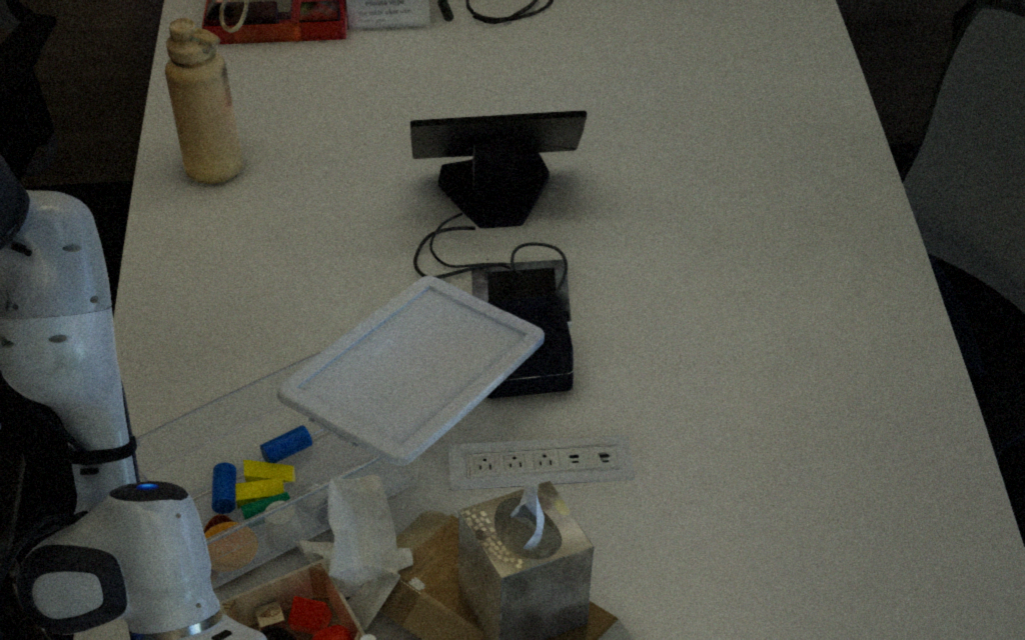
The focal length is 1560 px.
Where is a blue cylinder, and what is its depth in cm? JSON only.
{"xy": [273, 447], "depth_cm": 198.6}
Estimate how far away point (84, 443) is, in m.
1.54
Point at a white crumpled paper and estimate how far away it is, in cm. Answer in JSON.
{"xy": [363, 561], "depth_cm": 179.4}
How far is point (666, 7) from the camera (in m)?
2.79
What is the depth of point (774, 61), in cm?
265.8
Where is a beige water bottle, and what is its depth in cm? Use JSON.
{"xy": [216, 134], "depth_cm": 237.7}
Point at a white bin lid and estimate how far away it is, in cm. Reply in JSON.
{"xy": [434, 382], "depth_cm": 195.6}
